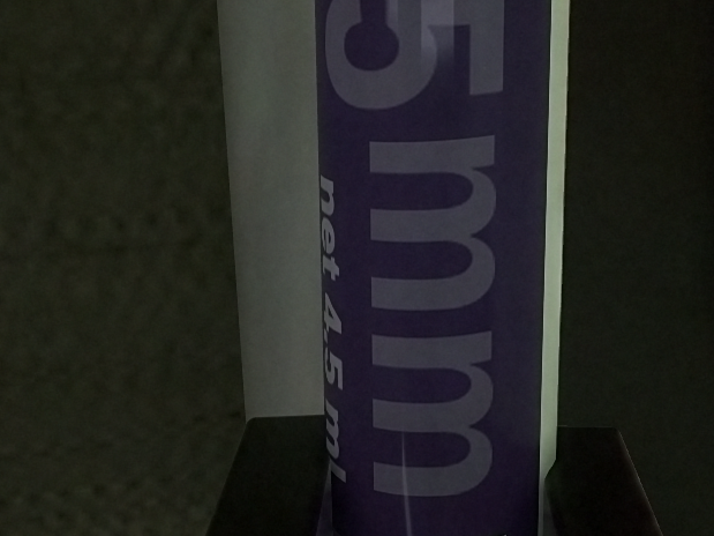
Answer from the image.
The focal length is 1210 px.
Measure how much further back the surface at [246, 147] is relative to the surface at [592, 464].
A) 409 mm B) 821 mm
B
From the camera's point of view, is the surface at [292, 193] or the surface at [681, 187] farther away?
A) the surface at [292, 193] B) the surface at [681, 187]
A
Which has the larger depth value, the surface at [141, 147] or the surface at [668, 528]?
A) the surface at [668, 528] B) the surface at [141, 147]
B
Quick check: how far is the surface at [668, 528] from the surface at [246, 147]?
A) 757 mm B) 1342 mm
A
